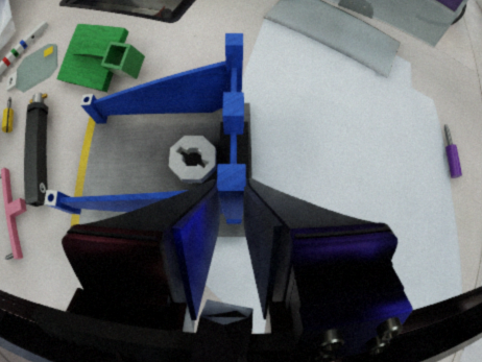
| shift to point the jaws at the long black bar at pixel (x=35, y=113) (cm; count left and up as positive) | 23.2, 0.8 |
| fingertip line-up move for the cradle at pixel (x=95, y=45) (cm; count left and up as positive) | 16.9, 7.4 |
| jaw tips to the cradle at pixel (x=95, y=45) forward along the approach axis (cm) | 19.7 |
